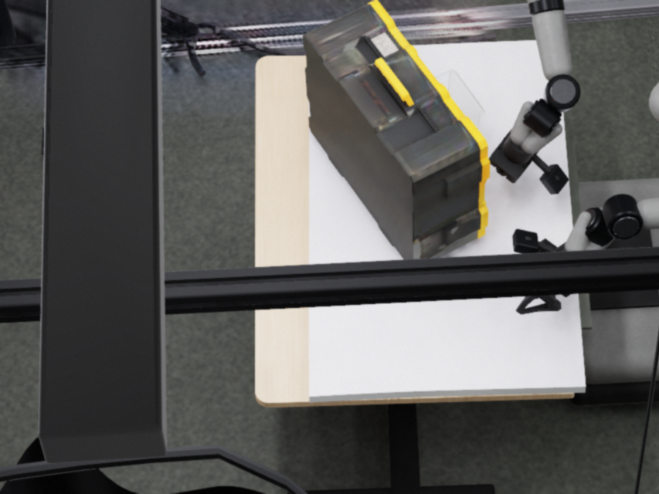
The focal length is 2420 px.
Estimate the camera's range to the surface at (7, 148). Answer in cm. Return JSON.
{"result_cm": 544}

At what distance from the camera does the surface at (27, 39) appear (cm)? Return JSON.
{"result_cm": 562}

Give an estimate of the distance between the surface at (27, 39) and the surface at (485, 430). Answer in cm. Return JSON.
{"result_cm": 147}

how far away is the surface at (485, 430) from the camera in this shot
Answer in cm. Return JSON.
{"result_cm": 500}

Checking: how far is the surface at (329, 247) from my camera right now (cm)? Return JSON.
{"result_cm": 455}

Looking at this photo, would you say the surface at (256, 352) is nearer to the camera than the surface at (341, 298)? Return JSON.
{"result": false}

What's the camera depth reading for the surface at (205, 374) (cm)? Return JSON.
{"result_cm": 510}

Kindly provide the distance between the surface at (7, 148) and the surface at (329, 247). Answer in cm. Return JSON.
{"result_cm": 117}

